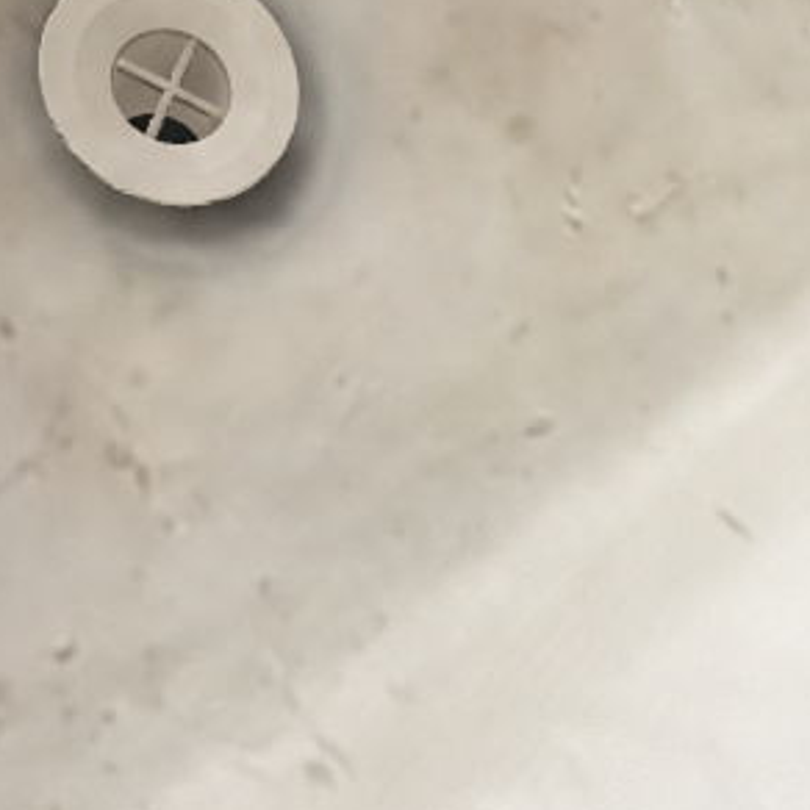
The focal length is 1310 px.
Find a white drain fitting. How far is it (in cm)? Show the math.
Pixel: (192, 26)
Edge pixels: (38, 80), (296, 80)
Apparent size = 296 − 38 = 258 px
Actual size ≈ 5.1 cm
Distance = focal length × actual size ÷ apparent size = 1310 × 5.1 ÷ 258 = 25.9 cm
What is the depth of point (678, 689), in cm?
23.5
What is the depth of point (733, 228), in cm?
30.8
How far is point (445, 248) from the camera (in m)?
0.292
